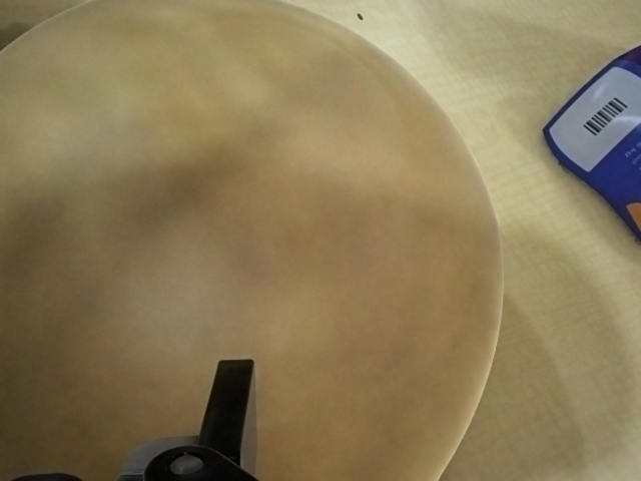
- does the gripper need to shift left to line up with the surface at x=36, y=146
Answer in JSON.
- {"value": true}
- move needed by the fingertips to reach the surface at x=572, y=426, gripper frame
I need it in cm. Round it. Answer in JSON. Use signs: + is left and down and forward.
- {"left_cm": -10, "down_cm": 12, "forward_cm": 19}
- Guess how far the surface at x=71, y=297 is from the lens. I need it in cm. Round it. Answer in JSON.
- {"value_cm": 22}
- How far forward, along the gripper's axis, is the surface at x=36, y=146 from the tips of the jaws in cm? Round it. Answer in JSON.
- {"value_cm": 8}
- How far to the side of the end effector does the surface at x=71, y=297 lie in cm? Round it. Answer in JSON. Count left as positive.
- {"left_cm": 10}
